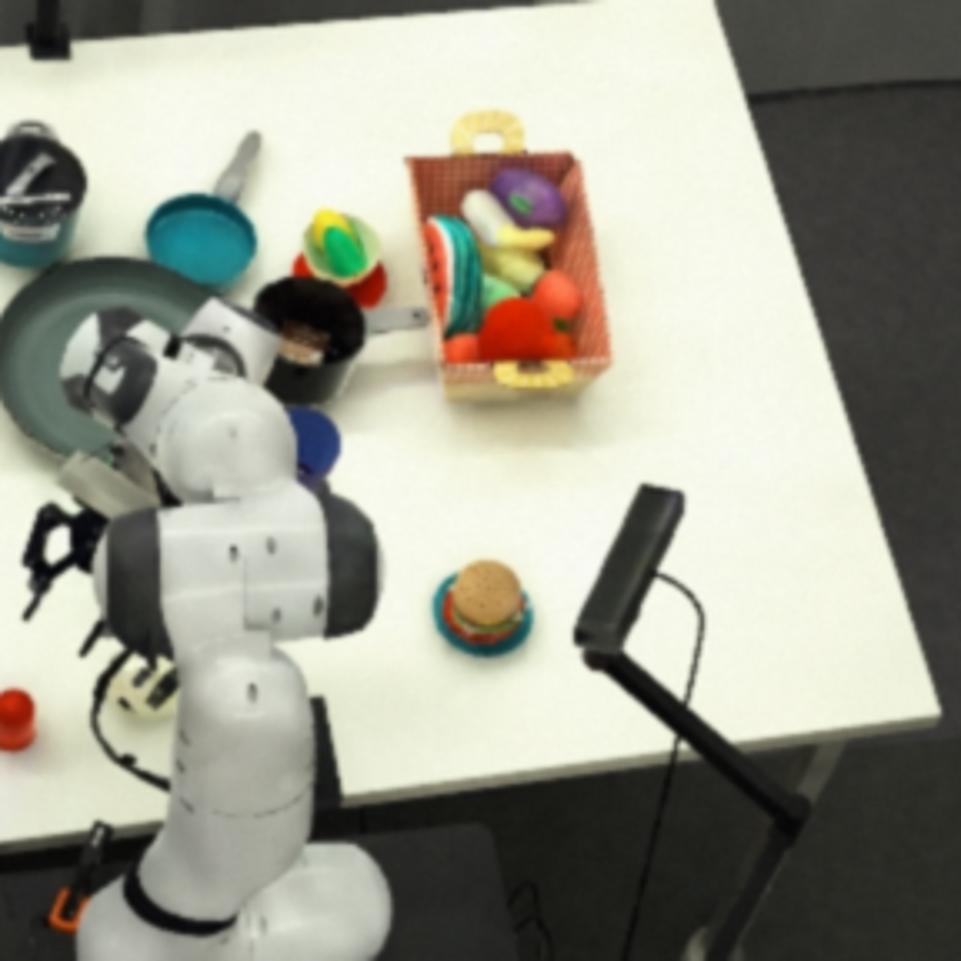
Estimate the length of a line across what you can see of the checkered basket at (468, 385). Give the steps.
True size ~ 31.0 cm
Opposite edges: (482, 110), (532, 399)
Apparent size = sqrt((532 - 482)**2 + (399 - 110)**2) = 293 px
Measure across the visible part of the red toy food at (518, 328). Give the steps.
True size ~ 7.5 cm
Opposite edges: (477, 331), (553, 327)
Apparent size = sqrt((553 - 477)**2 + (331 - 327)**2) = 76 px
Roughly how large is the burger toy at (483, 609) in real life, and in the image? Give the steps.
True size ~ 8.2 cm
Opposite edges: (483, 560), (483, 644)
Apparent size = 644 - 560 = 84 px
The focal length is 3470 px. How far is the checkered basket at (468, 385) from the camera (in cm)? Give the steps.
Distance from the camera = focal length * true size / apparent size = 3470 * 31.0 / 293 = 367.1 cm
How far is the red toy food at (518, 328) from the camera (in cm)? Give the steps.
Distance from the camera = focal length * true size / apparent size = 3470 * 7.5 / 76 = 342.4 cm
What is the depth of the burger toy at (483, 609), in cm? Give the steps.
Distance from the camera = focal length * true size / apparent size = 3470 * 8.2 / 84 = 338.7 cm
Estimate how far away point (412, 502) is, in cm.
343.2
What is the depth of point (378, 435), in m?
3.466
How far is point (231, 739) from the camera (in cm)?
256.7
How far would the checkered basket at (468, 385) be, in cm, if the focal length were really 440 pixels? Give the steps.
Distance from the camera = focal length * true size / apparent size = 440 * 31.0 / 293 = 46.6 cm
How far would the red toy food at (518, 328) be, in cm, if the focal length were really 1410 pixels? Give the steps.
Distance from the camera = focal length * true size / apparent size = 1410 * 7.5 / 76 = 139.1 cm
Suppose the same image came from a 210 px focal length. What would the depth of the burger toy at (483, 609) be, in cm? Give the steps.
Distance from the camera = focal length * true size / apparent size = 210 * 8.2 / 84 = 20.5 cm
